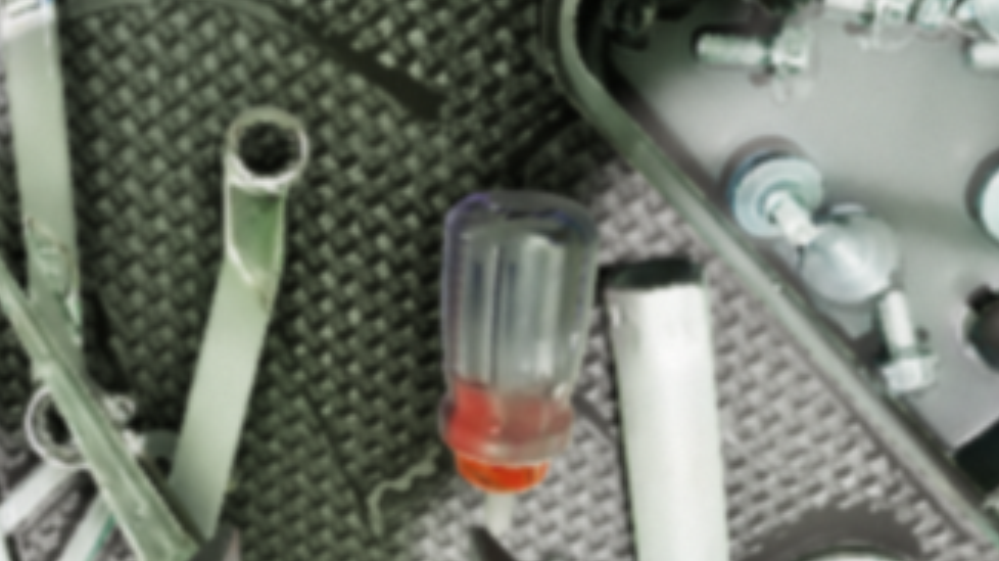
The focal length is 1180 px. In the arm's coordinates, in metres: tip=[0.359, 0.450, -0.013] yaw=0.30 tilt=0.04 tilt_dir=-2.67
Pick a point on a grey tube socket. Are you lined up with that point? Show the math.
Grey tube socket: at (645, 298)
Where the gripper would land: (371, 372)
Offset right in the picture: about 0.046 m
Offset up in the picture: about 0.021 m
Picture right, in the arm's axes = (cos(yaw), sin(yaw)) = (cos(0.30), sin(0.30)) = (0.955, 0.296)
Picture up, in the arm's axes = (-sin(yaw), cos(yaw)) = (-0.296, 0.955)
Move = offset right * picture right + offset up * picture up = 0.046 * (0.955, 0.296) + 0.021 * (-0.296, 0.955) = (0.038, 0.034) m
New position = tip + move = (0.359, 0.450) + (0.038, 0.034) = (0.397, 0.484) m
Distance to move = sqrt(0.038^2 + 0.034^2) = 0.051 m
Lined up (within 0.02 m)? 0.051 >= 0.02, so no
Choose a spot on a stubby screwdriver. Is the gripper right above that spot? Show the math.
Stubby screwdriver: at (488, 283)
Where the gripper would land: (371, 372)
Offset right in the picture: about 0.020 m
Offset up in the picture: about 0.026 m
Picture right, in the arm's axes = (cos(yaw), sin(yaw)) = (cos(0.30), sin(0.30)) = (0.955, 0.296)
Picture up, in the arm's axes = (-sin(yaw), cos(yaw)) = (-0.296, 0.955)
Move = offset right * picture right + offset up * picture up = 0.020 * (0.955, 0.296) + 0.026 * (-0.296, 0.955) = (0.011, 0.031) m
New position = tip + move = (0.359, 0.450) + (0.011, 0.031) = (0.370, 0.481) m
Distance to move = sqrt(0.011^2 + 0.031^2) = 0.033 m
Lined up (within 0.02 m)? 0.033 >= 0.02, so no
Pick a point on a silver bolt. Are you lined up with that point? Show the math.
Silver bolt: at (752, 50)
Where the gripper would land: (371, 372)
Offset right in the picture: about 0.062 m
Offset up in the picture: about 0.061 m
Picture right, in the arm's axes = (cos(yaw), sin(yaw)) = (cos(0.30), sin(0.30)) = (0.955, 0.296)
Picture up, in the arm's axes = (-sin(yaw), cos(yaw)) = (-0.296, 0.955)
Move = offset right * picture right + offset up * picture up = 0.062 * (0.955, 0.296) + 0.061 * (-0.296, 0.955) = (0.041, 0.077) m
New position = tip + move = (0.359, 0.450) + (0.041, 0.077) = (0.400, 0.527) m
Distance to move = sqrt(0.041^2 + 0.077^2) = 0.087 m
Lined up (within 0.02 m)? 0.087 >= 0.02, so no
